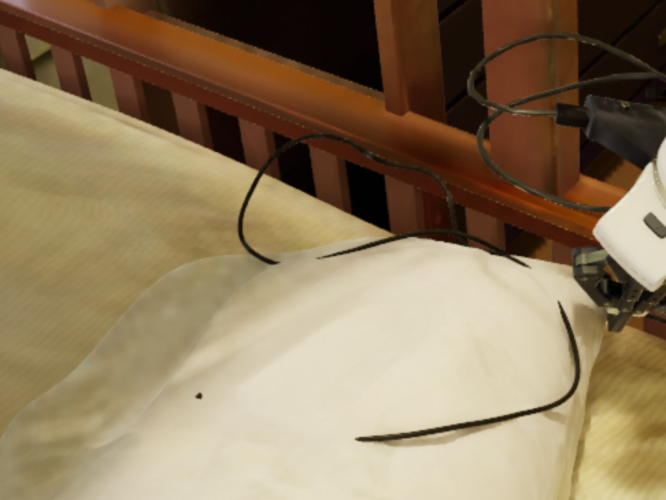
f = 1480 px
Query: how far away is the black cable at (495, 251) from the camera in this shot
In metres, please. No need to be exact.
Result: 1.2 m.
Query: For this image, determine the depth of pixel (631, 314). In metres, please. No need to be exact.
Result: I'd estimate 1.2 m.
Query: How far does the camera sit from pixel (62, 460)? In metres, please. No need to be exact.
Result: It's roughly 1.1 m from the lens.
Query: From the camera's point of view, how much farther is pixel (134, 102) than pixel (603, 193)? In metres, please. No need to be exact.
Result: 0.4 m behind.
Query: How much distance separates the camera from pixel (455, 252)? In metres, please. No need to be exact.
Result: Somewhere near 1.2 m.
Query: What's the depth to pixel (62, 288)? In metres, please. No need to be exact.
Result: I'd say 1.4 m.
